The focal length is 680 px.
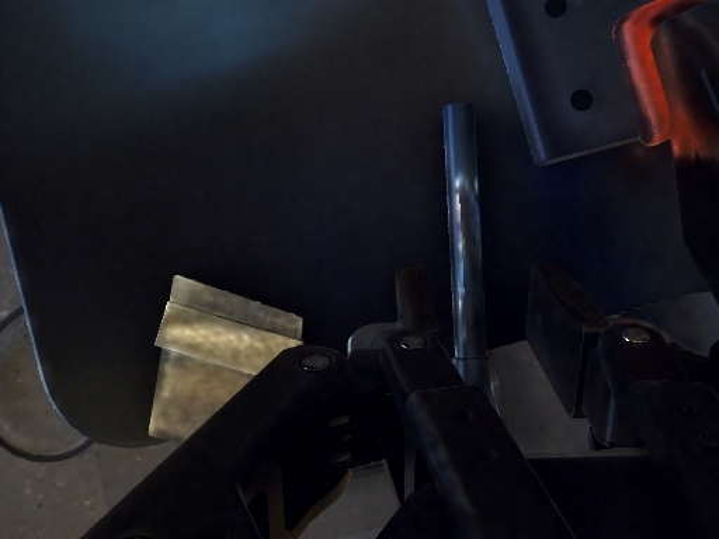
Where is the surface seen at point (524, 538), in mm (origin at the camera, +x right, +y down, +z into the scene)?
(19, 30, 76)

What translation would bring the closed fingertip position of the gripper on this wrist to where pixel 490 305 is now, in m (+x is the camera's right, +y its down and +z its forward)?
(0.007, 0.003, 0.016)

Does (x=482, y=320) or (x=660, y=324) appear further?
(x=660, y=324)

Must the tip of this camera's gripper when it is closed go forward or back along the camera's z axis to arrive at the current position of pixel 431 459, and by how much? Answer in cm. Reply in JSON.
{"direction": "back", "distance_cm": 7.9}

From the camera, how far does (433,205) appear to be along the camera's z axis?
18.8 cm

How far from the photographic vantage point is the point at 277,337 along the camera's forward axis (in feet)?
0.581

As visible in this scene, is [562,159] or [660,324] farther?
[660,324]

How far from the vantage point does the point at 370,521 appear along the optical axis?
3.188 feet

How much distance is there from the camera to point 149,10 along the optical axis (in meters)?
0.188

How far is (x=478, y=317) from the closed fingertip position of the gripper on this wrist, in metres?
0.009

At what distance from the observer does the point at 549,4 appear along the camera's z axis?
0.177 meters

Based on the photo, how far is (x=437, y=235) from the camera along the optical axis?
0.188 m

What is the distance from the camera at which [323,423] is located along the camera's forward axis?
0.118 meters

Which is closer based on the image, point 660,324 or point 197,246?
point 197,246

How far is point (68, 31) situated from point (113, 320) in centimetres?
8.1

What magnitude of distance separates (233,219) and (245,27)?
0.054 m

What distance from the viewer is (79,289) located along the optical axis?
0.610 ft

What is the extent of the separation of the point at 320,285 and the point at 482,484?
0.356 feet

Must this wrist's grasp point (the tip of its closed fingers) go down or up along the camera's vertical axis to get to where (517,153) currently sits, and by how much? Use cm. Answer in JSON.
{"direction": "up", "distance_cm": 4.0}

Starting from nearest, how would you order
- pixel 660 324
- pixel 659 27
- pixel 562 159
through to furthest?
pixel 659 27, pixel 562 159, pixel 660 324

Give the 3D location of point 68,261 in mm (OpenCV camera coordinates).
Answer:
(-80, -2, 186)

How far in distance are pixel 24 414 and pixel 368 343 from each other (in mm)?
983

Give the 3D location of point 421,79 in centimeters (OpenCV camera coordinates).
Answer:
(1.7, -5.3, 18.9)

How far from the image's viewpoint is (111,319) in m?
0.186

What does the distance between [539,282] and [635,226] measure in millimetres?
47

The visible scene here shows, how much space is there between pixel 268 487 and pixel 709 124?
124mm

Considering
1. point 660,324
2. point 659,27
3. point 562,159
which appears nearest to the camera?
point 659,27
